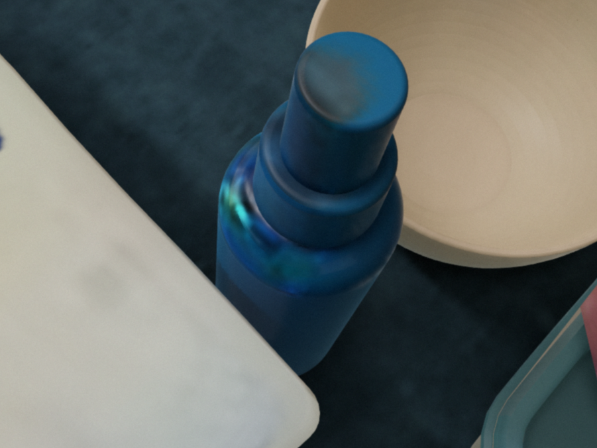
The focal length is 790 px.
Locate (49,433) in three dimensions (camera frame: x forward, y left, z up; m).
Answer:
(0.156, 0.049, -0.041)

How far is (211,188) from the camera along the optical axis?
287 mm

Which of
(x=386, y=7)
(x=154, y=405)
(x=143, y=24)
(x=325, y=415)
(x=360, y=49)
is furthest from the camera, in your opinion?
(x=143, y=24)

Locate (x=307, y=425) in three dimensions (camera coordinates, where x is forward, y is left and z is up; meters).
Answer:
(0.159, -0.002, -0.040)

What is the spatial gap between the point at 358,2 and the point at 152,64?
0.273 ft

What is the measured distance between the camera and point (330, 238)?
157 mm

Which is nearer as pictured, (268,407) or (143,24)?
(268,407)

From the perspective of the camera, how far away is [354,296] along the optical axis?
7.13 inches

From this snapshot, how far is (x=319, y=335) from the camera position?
0.684 feet

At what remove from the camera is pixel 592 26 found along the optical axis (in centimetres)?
27.8

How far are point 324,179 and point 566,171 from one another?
0.564 ft

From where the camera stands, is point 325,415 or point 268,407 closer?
point 268,407

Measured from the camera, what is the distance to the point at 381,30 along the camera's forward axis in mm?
291

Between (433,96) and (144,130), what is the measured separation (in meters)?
0.110

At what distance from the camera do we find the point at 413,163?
11.60 inches

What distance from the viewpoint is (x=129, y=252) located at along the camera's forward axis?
0.552ft

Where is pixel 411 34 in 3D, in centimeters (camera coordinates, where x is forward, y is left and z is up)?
(29.7, -4.2, 7.1)

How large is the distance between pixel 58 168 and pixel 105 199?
1.3cm

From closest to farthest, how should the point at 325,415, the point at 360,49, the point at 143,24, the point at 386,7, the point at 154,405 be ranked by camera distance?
the point at 360,49
the point at 154,405
the point at 325,415
the point at 386,7
the point at 143,24

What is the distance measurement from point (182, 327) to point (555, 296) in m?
0.170

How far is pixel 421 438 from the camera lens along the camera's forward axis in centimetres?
26.3

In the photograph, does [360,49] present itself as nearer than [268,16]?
Yes

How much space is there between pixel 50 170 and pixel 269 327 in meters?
0.065
